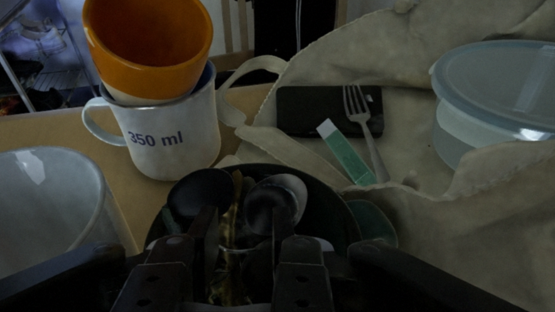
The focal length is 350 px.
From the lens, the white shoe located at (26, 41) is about 1276 mm away.
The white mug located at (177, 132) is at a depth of 282 mm.
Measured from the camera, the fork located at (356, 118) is 353 mm away.
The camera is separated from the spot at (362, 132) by 354 mm.
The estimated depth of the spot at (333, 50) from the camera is 433 mm.
